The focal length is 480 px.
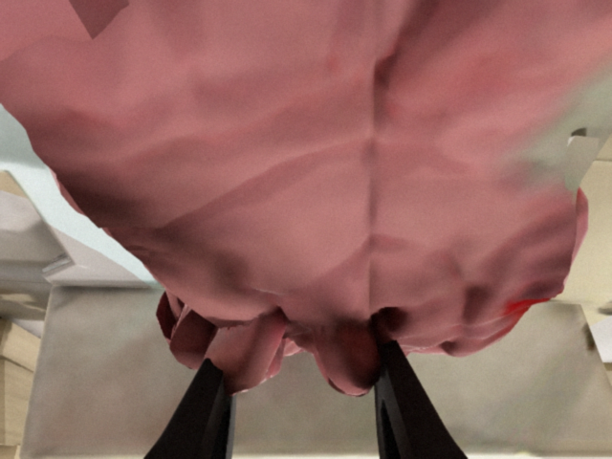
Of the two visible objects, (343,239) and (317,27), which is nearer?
(317,27)

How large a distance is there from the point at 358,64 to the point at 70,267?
0.18m

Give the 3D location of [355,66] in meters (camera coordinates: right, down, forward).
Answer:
(0.006, -0.019, 0.058)

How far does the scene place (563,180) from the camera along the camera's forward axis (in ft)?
0.27

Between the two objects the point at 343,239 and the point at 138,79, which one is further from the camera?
the point at 343,239

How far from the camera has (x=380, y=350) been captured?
110mm

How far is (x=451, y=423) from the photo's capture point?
0.693 ft

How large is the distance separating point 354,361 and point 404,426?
17mm

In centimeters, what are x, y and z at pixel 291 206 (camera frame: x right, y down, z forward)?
(-0.2, -0.4, 7.2)

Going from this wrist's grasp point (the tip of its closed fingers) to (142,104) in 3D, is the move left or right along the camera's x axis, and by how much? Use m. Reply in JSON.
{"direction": "left", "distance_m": 0.017}

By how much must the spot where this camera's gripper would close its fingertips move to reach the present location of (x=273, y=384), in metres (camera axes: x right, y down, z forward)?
(-0.014, 0.039, 0.090)

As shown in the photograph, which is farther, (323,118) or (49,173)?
(49,173)

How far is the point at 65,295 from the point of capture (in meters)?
0.22

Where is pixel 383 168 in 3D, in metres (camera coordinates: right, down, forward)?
(0.012, -0.010, 0.076)

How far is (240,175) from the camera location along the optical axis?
62 mm

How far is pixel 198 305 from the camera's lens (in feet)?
0.31

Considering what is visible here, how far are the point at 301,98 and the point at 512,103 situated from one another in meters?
0.03

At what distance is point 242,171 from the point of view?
0.06 m

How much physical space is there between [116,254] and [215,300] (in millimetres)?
118

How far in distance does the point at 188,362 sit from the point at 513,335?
0.589ft

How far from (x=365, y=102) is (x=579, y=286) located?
0.21 m

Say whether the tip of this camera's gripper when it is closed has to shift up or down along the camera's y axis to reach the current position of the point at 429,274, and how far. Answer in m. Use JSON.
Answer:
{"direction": "up", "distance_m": 0.019}

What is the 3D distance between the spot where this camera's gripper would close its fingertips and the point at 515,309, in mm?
50

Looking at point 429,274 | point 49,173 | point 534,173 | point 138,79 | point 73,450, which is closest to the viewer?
point 138,79

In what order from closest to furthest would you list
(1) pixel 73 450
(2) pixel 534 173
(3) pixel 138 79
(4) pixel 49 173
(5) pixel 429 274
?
(3) pixel 138 79, (2) pixel 534 173, (5) pixel 429 274, (4) pixel 49 173, (1) pixel 73 450

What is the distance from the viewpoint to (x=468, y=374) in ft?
0.73

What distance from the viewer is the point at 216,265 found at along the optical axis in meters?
0.08
